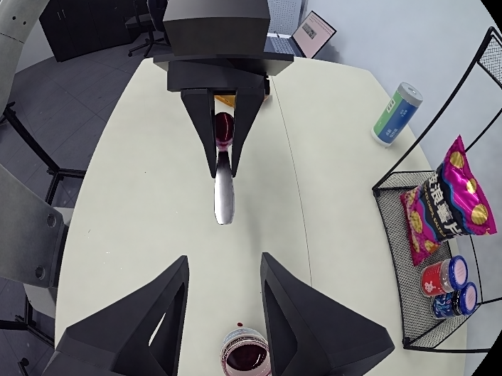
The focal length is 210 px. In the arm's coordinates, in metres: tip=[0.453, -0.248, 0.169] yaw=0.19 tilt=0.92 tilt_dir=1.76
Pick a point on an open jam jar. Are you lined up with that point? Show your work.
Open jam jar: pixel (244, 345)
Where the gripper would land, going straight down: (226, 283)
Gap right in the picture: about 0.023 m
Gap up in the picture: about -0.084 m
Picture right, in the arm's axes = (cos(yaw), sin(yaw)) = (cos(0.19), sin(0.19)) = (0.982, 0.189)
Picture up, in the arm's axes = (-sin(yaw), cos(yaw)) = (-0.189, 0.982)
Move = gap right * picture right + gap up * picture up = 0.023 * (0.982, 0.189) + (-0.084) * (-0.189, 0.982) = (0.038, -0.078) m
Goal = tip + move = (0.453, -0.248) + (0.038, -0.078) = (0.491, -0.326) m
Length of the move = sqrt(0.038^2 + (-0.078)^2) = 0.087 m
Lined up (within 0.02 m)? 0.087 >= 0.02, so no
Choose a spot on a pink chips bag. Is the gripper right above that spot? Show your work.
Pink chips bag: pixel (441, 215)
Where the gripper would land, going straight down: (226, 283)
Gap right in the picture: about 0.301 m
Gap up in the picture: about 0.040 m
Picture right, in the arm's axes = (cos(yaw), sin(yaw)) = (cos(0.19), sin(0.19)) = (0.982, 0.189)
Picture up, in the arm's axes = (-sin(yaw), cos(yaw)) = (-0.189, 0.982)
Move = gap right * picture right + gap up * picture up = 0.301 * (0.982, 0.189) + 0.040 * (-0.189, 0.982) = (0.288, 0.096) m
Goal = tip + move = (0.453, -0.248) + (0.288, 0.096) = (0.741, -0.152) m
Length of the move = sqrt(0.288^2 + 0.096^2) = 0.304 m
Lined up (within 0.02 m)? 0.304 >= 0.02, so no
